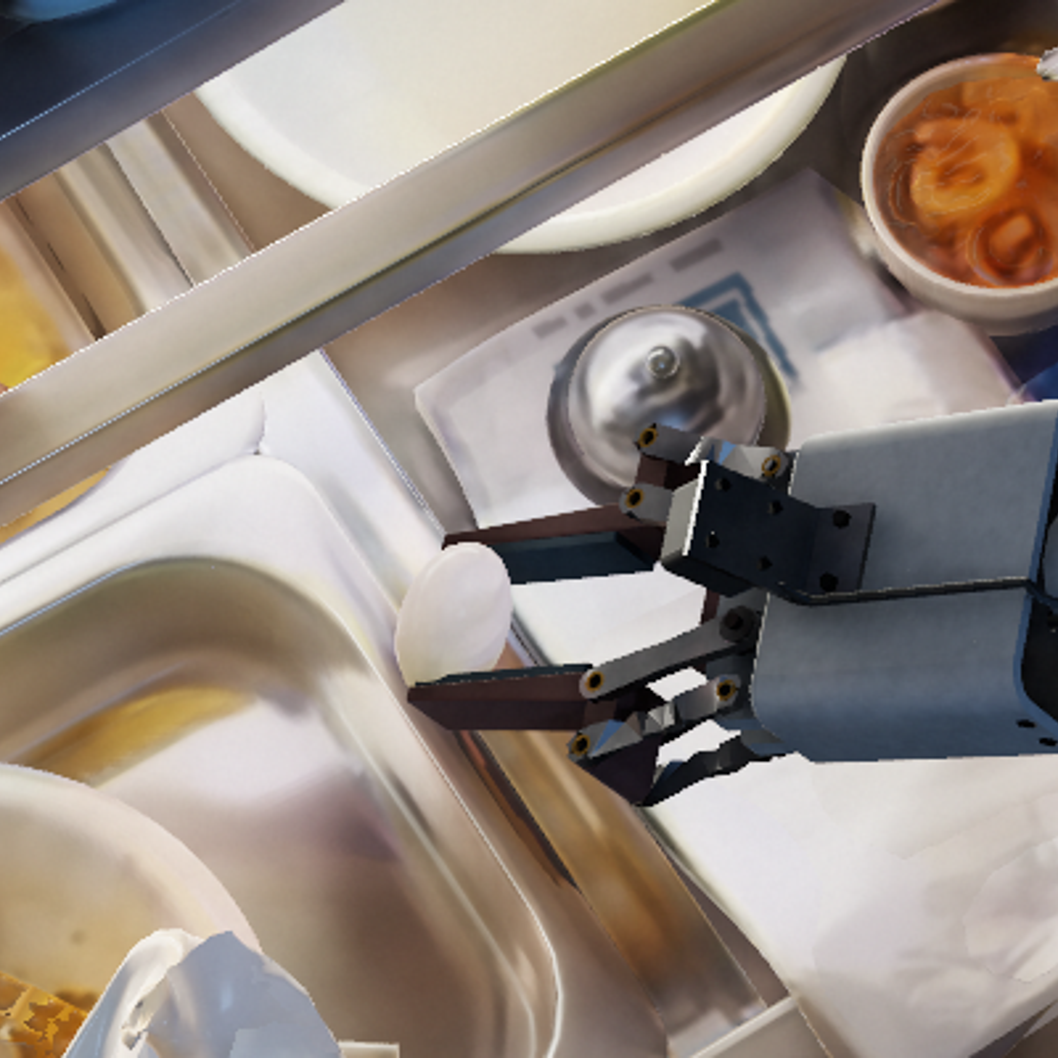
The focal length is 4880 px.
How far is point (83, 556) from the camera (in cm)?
165.6
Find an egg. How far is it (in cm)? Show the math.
Position in the image: (440, 630)
Opposite edges: (396, 622), (512, 599)
Size in pixels = √((512 − 396)² + (622 − 599)²) = 118 px
True size ≈ 3.2 cm
Distance = focal length × true size / size in pixels = 4880 × 3.2 / 118 = 132.3 cm
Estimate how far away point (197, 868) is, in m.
1.59
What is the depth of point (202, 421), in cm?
167.9
